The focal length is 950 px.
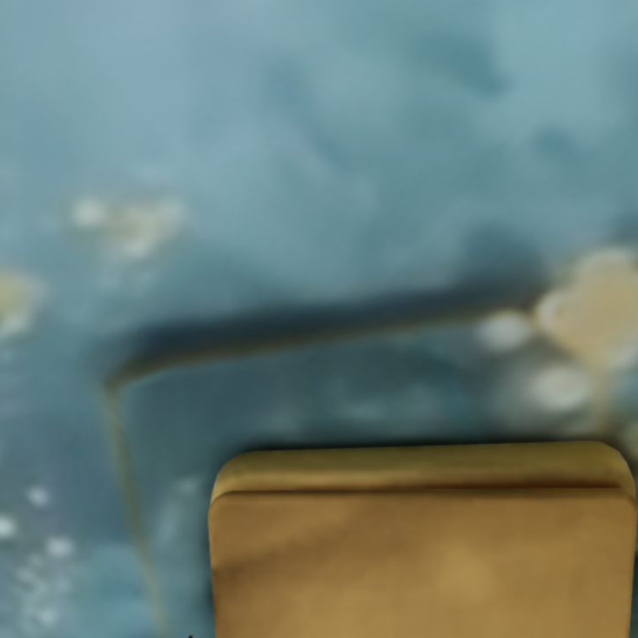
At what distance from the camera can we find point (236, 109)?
133 mm

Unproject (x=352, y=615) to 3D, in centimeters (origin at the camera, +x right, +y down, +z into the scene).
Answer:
(0.5, 4.6, 15.3)

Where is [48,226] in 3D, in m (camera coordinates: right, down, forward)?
(-0.039, -0.014, 0.142)

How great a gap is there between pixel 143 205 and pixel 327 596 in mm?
66

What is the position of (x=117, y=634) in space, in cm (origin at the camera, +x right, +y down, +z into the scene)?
(-3.4, 5.3, 17.2)

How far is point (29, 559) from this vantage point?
0.17 meters

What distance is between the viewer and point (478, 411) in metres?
0.15

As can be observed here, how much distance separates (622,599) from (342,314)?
0.06 meters

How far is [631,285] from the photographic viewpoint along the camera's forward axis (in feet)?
0.46

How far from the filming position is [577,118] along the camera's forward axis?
13.0cm

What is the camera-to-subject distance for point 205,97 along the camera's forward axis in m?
0.13

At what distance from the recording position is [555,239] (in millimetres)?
138

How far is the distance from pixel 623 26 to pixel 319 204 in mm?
49

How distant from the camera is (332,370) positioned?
0.487 ft

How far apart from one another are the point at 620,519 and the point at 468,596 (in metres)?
0.03

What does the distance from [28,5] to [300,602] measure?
96mm

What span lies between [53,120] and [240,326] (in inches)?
1.58

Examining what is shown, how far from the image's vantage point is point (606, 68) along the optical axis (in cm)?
12.7
